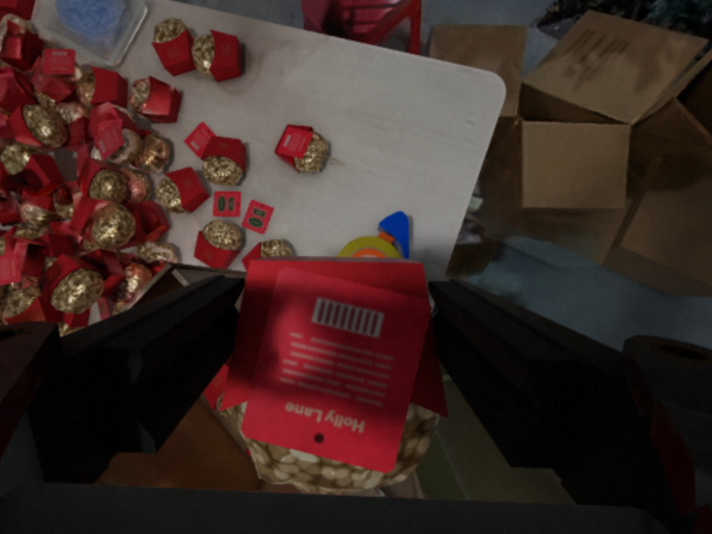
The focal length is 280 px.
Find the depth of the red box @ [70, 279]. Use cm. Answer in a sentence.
Along the camera's viewing axis, the red box @ [70, 279] is 37 cm out.
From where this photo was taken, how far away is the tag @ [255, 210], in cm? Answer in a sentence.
Looking through the camera, the tag @ [255, 210] is about 52 cm away.
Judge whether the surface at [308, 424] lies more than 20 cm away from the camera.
no
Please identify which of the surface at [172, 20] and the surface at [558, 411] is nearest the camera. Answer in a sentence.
Out of the surface at [172, 20] and the surface at [558, 411], closest to the camera is the surface at [558, 411].
